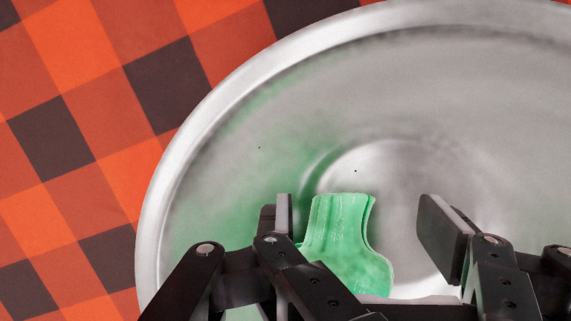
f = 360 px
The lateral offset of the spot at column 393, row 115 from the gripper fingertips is 19 mm right.
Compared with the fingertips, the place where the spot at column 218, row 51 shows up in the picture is higher.
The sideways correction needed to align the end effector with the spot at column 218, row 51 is 63 mm left.
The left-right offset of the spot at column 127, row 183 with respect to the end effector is 120 mm left.
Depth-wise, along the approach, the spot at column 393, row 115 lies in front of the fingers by 12 mm.
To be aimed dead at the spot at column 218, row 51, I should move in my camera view up.
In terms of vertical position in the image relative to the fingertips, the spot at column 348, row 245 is further down.
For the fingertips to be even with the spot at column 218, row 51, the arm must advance 31 mm.
